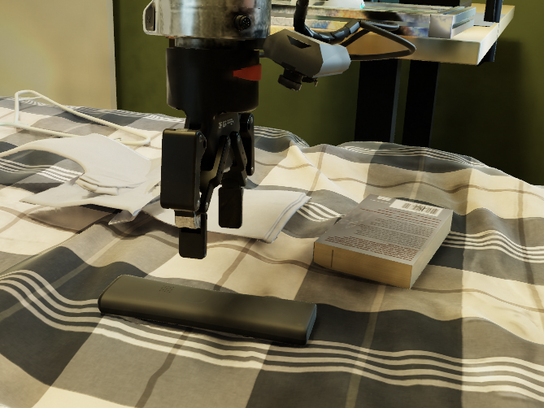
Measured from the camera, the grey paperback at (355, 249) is 65 cm away.
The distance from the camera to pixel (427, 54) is 109 cm.
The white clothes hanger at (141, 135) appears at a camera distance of 106 cm.
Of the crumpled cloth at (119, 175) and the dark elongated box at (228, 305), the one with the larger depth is the crumpled cloth.
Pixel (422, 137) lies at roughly 213 cm from the camera.
